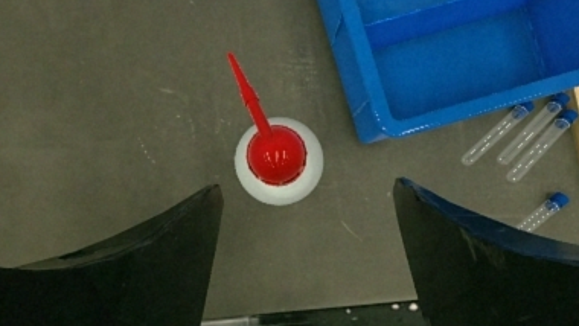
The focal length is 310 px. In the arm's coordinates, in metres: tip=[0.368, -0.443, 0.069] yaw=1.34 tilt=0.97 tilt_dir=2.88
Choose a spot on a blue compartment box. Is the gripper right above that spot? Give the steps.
Blue compartment box: at (483, 0)
Going straight down, the gripper lands at: (301, 180)
Error right in the image ≈ 0.158 m
Error up in the image ≈ 0.145 m
Image right, in the arm's axes = (cos(yaw), sin(yaw)) = (cos(1.34), sin(1.34)) = (0.229, 0.973)
Image up, in the arm's axes = (-sin(yaw), cos(yaw)) = (-0.973, 0.229)
Move = error right · image right + error up · image up = 0.158 · (0.229, 0.973) + 0.145 · (-0.973, 0.229) = (-0.105, 0.187) m
Goal = tip + move = (0.368, -0.443) + (-0.105, 0.187) = (0.263, -0.256) m
Distance to move = √((-0.105)² + 0.187²) = 0.214 m
Lined up (within 0.02 m)? 0.214 ≥ 0.02, so no
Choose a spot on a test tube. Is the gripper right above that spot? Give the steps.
Test tube: at (546, 118)
Going straight down, the gripper lands at: (301, 180)
Error right in the image ≈ 0.235 m
Error up in the image ≈ 0.053 m
Image right, in the arm's axes = (cos(yaw), sin(yaw)) = (cos(1.34), sin(1.34)) = (0.229, 0.973)
Image up, in the arm's axes = (-sin(yaw), cos(yaw)) = (-0.973, 0.229)
Move = error right · image right + error up · image up = 0.235 · (0.229, 0.973) + 0.053 · (-0.973, 0.229) = (0.002, 0.241) m
Goal = tip + move = (0.368, -0.443) + (0.002, 0.241) = (0.370, -0.202) m
Distance to move = √(0.002² + 0.241²) = 0.241 m
Lined up (within 0.02 m)? 0.241 ≥ 0.02, so no
